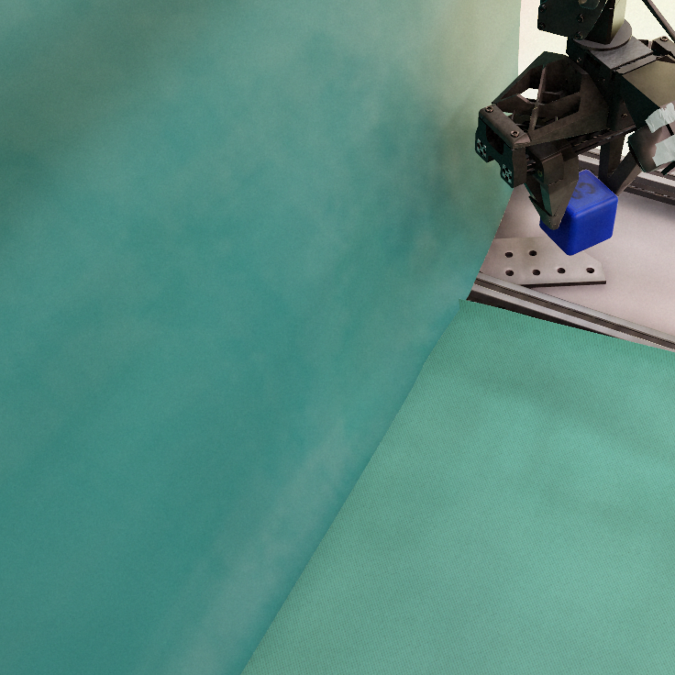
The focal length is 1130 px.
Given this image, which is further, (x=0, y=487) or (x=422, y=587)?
(x=422, y=587)

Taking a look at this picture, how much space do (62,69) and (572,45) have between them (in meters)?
0.40

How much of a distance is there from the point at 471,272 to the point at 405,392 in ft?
0.35

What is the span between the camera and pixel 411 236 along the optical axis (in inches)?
29.92

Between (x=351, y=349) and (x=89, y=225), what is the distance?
1.012ft

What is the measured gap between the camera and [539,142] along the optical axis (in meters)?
0.70

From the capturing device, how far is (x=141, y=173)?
0.45 metres

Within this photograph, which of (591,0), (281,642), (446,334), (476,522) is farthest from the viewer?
(446,334)

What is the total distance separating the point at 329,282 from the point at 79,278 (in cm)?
24.7

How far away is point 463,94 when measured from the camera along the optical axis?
0.78m

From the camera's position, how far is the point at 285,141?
554 mm

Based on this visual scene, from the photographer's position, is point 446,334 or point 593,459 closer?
point 593,459

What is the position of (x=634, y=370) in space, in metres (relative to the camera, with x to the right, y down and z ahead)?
(0.203, 0.022, 0.769)

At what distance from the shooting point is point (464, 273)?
2.671ft

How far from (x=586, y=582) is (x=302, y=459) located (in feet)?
0.61

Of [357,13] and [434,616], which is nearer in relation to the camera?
[357,13]

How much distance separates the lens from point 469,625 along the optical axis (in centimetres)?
67.0

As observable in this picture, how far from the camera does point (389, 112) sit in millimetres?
664

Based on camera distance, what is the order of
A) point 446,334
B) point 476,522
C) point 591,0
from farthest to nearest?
point 446,334, point 476,522, point 591,0

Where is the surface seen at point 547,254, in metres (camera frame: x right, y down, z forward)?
(0.161, -0.063, 0.860)

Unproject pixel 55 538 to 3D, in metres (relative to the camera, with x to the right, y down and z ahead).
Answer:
(-0.119, 0.085, 0.484)

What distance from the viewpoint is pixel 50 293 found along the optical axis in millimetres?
423

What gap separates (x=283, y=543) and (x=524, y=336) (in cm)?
23.5
